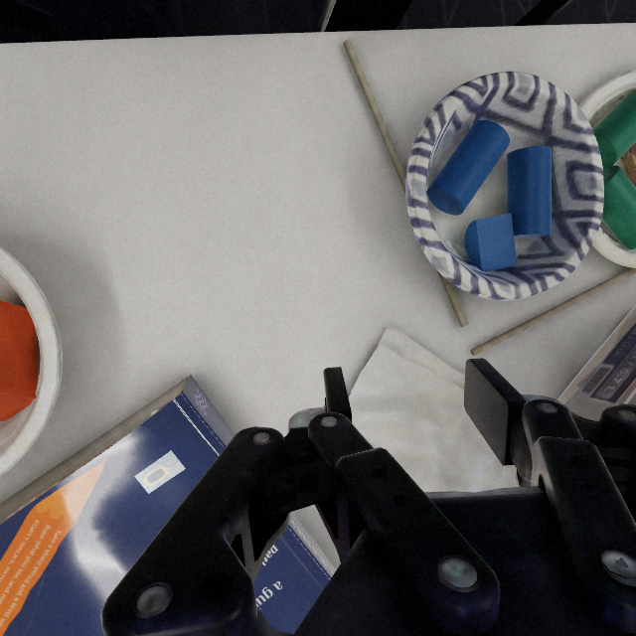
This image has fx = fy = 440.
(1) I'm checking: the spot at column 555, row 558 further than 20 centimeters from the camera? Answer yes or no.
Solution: no
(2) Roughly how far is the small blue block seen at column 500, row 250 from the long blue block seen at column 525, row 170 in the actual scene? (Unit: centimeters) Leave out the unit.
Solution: 5.7
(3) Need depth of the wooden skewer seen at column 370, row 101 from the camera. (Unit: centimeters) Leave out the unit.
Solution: 30.5
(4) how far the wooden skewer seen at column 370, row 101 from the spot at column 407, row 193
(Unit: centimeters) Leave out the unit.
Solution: 7.6
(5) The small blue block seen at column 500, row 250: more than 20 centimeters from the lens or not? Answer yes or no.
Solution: yes
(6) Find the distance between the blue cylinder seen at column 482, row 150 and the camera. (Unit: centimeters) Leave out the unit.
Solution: 29.5
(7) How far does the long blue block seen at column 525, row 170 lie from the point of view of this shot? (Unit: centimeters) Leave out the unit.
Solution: 30.7
